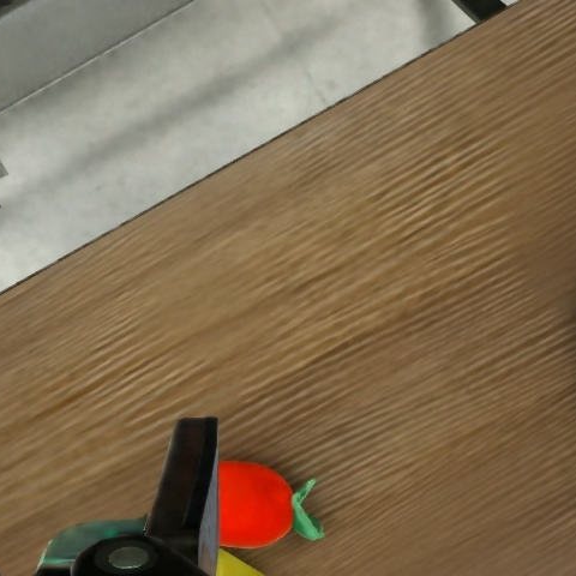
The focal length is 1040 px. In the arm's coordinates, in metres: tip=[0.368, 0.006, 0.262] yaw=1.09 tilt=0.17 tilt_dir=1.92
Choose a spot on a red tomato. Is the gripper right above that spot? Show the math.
Red tomato: pixel (265, 516)
Where the gripper would land: (283, 214)
Error right in the image ≈ -0.011 m
Error up in the image ≈ -0.140 m
Image right, in the arm's axes = (cos(yaw), sin(yaw)) = (cos(1.09), sin(1.09)) = (0.462, 0.887)
Image up, in the arm's axes = (-sin(yaw), cos(yaw)) = (-0.887, 0.462)
Move = error right × image right + error up × image up = -0.011 × (0.462, 0.887) + (-0.140) × (-0.887, 0.462) = (0.119, -0.074) m
Goal = tip + move = (0.368, 0.006) + (0.119, -0.074) = (0.487, -0.068) m
Length of the move = √(0.119² + (-0.074)²) = 0.140 m
Lined up (within 0.02 m)? 0.140 ≥ 0.02, so no
